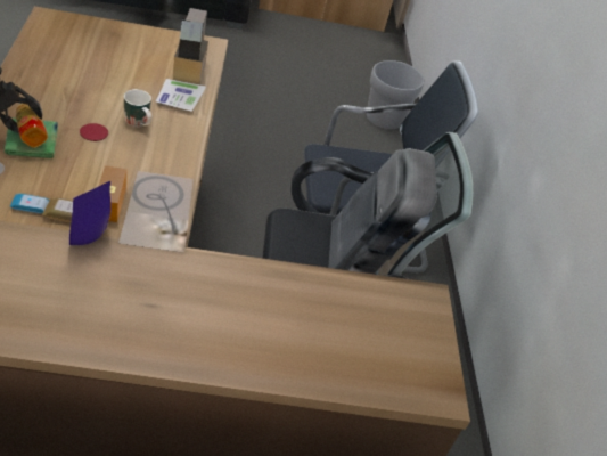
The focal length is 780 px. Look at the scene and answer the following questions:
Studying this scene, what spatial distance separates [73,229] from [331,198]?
1.316 meters

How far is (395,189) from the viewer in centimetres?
251.1

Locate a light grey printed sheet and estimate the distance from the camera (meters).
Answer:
(170, 201), 2.382 meters

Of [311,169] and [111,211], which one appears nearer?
[111,211]

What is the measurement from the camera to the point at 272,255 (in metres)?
2.773

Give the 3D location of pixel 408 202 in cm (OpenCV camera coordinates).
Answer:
(33.2, -8.1, 247.3)

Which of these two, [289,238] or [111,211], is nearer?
[111,211]

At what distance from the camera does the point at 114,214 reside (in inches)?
88.78

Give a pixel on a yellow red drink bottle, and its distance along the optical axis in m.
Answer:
(26, 122), 2.354 m

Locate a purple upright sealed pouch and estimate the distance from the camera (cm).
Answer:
(89, 221), 214.4 cm

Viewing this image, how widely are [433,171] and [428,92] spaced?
0.792 meters

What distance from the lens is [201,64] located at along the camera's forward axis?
279.6cm

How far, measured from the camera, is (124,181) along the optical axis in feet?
7.614

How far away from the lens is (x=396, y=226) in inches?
99.25

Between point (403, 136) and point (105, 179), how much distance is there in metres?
1.496

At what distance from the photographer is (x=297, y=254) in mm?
2802

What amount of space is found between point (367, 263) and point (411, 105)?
1027 millimetres

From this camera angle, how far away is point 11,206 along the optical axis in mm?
2224

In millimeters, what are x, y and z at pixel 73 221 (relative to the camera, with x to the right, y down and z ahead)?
(-628, -17, 2110)

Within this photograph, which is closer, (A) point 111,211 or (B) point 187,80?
(A) point 111,211

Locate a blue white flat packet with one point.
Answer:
[32, 202]
